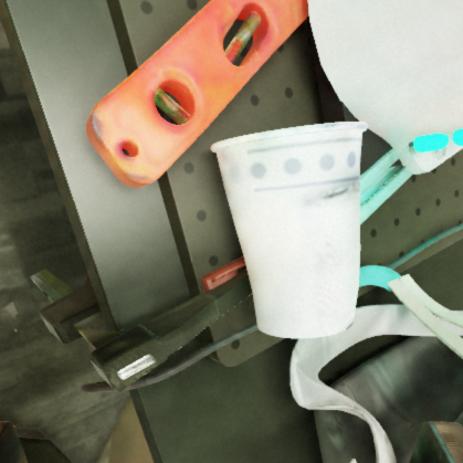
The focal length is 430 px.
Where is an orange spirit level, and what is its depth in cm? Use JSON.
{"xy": [195, 60], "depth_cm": 20.3}
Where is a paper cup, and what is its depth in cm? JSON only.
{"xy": [303, 176], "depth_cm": 18.0}
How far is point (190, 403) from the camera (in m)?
0.25
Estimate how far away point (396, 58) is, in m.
0.21
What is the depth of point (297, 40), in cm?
25.5
